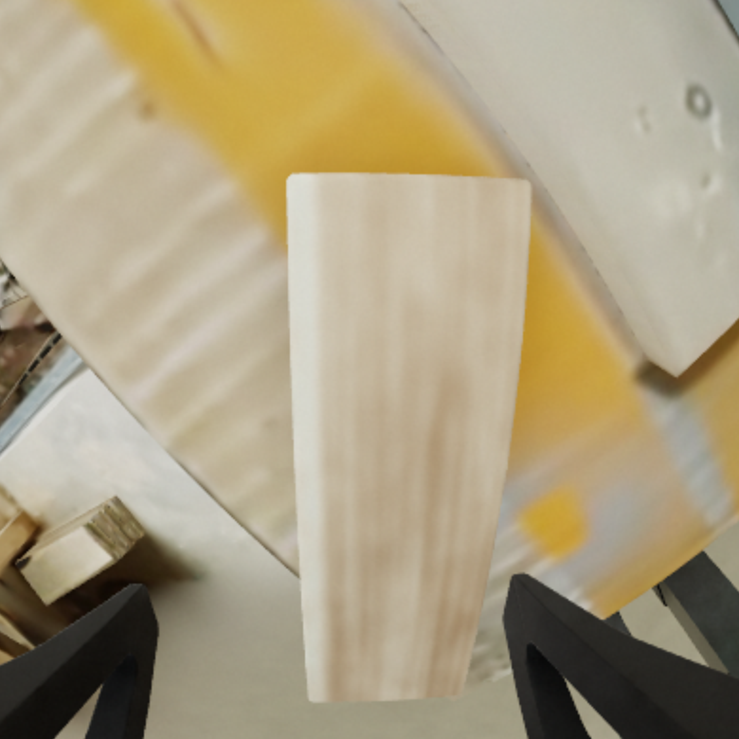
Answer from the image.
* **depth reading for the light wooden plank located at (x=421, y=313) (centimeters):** 10
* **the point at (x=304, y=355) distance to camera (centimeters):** 11
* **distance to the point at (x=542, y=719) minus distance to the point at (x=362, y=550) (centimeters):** -4
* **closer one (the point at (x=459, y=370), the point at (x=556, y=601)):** point at (x=556, y=601)
